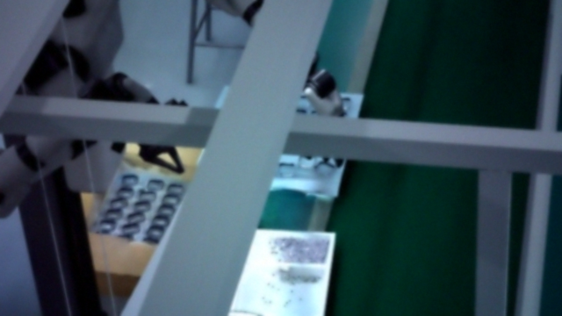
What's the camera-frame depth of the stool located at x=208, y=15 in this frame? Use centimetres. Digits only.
493
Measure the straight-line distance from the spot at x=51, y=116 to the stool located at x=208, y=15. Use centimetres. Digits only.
348
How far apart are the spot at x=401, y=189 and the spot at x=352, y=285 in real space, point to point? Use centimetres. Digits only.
33
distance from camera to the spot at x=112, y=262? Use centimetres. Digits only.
362
